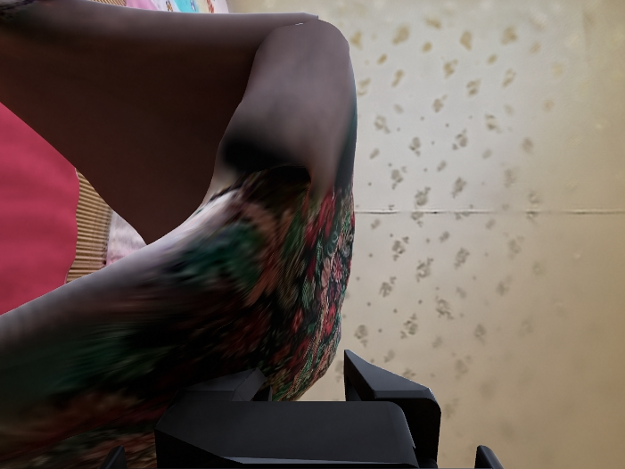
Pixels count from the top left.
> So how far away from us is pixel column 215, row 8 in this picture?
about 50.9 inches
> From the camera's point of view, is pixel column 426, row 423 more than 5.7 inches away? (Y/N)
N
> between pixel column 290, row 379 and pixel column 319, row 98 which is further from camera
pixel column 290, row 379
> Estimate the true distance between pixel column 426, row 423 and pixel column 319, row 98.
about 5.3 inches
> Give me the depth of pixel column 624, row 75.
about 58.0 inches
